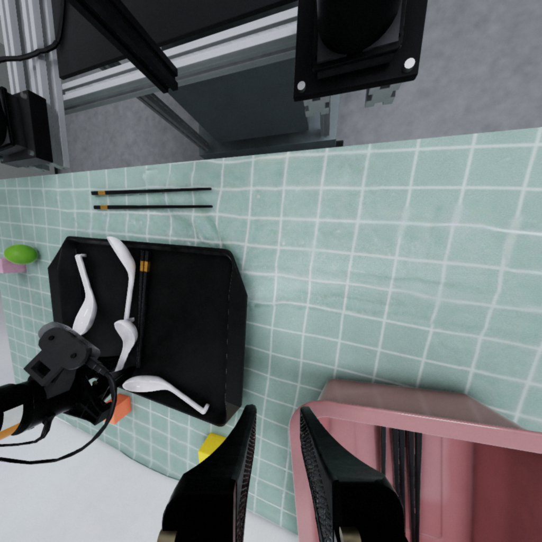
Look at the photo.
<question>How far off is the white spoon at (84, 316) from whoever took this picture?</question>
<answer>The depth is 36 centimetres.</answer>
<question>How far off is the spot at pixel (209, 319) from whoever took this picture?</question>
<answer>The depth is 29 centimetres.</answer>
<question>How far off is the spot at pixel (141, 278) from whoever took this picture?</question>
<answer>The depth is 31 centimetres.</answer>
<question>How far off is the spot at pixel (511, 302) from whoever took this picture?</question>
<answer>The depth is 18 centimetres.</answer>
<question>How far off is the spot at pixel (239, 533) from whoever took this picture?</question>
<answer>The depth is 8 centimetres.</answer>
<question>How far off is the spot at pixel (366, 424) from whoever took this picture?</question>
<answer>The depth is 24 centimetres.</answer>
